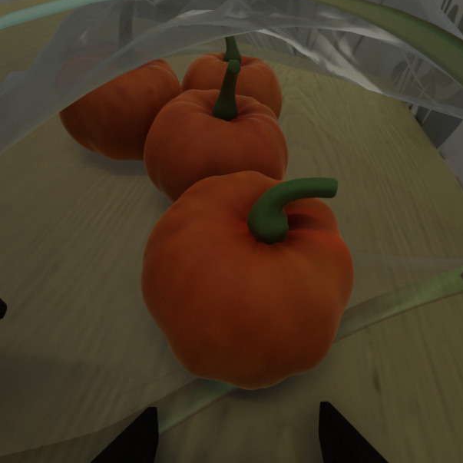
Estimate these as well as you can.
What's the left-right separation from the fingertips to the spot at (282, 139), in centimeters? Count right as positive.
2.3
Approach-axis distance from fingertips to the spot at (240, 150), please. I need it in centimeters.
5.2
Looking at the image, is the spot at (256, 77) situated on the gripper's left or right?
right
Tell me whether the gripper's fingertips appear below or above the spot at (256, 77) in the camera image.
below
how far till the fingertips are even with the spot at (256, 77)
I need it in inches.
4.7
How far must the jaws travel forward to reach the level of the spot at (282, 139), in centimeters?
7.1
